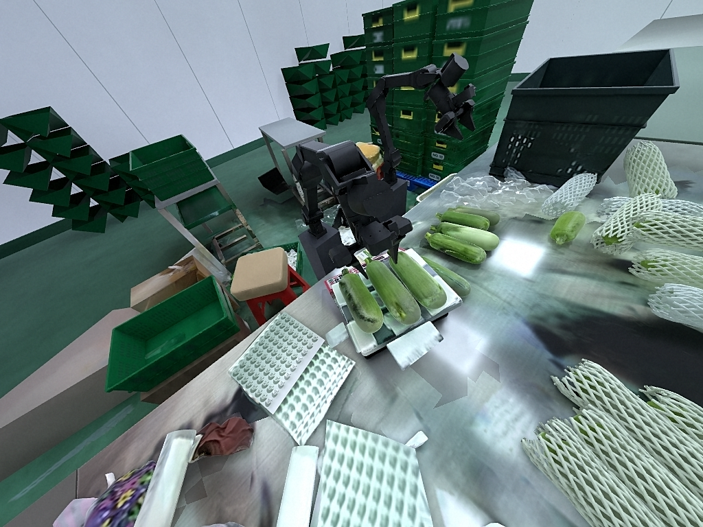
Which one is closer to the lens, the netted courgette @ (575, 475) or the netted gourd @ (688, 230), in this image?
The netted courgette
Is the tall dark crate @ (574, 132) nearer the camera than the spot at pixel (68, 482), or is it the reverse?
The spot at pixel (68, 482)
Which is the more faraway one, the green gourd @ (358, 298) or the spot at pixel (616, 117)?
The spot at pixel (616, 117)
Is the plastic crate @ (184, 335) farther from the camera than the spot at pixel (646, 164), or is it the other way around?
The plastic crate @ (184, 335)
